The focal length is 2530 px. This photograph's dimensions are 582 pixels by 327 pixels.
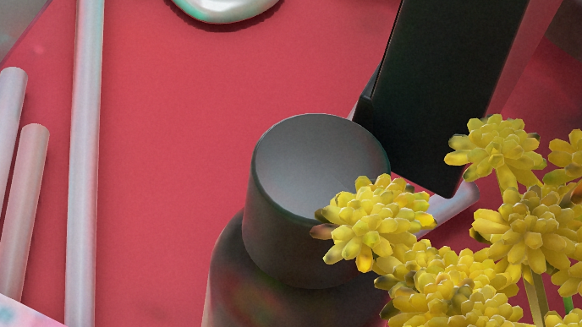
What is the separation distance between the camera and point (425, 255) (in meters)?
0.45

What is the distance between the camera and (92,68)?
0.65 metres

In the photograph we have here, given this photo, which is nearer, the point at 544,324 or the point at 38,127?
the point at 544,324

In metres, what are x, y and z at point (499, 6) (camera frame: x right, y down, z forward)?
(0.040, -0.030, 0.482)

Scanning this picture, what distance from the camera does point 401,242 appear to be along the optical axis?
45.3 cm

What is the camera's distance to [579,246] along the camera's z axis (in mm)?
437

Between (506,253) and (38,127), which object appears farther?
(38,127)

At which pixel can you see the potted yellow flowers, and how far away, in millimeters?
(481, 288), 431 millimeters

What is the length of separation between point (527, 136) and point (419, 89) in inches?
1.73

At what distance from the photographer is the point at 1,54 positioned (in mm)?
662

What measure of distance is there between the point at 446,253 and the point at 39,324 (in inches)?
6.54

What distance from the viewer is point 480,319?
42.3 cm

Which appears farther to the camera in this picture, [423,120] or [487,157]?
[423,120]

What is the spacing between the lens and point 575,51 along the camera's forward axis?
25.91 inches

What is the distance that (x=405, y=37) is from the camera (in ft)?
1.64

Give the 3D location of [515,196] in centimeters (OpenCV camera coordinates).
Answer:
(3.9, 0.6, 43.8)

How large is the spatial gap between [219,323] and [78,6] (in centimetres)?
15.2
